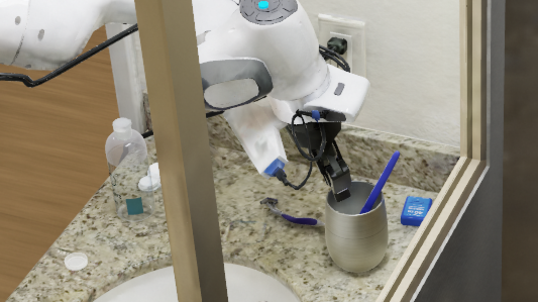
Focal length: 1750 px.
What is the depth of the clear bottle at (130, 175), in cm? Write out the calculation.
Actual size ≈ 5.8 cm
Edge pixels: (110, 179), (150, 172)
Apparent size = sqrt((150 - 110)^2 + (179 - 172)^2) = 41 px
Distance = focal length * actual size / apparent size = 1750 * 5.8 / 41 = 247.6 cm
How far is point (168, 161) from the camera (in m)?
1.503
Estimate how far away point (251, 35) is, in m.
2.139
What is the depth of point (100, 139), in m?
4.112
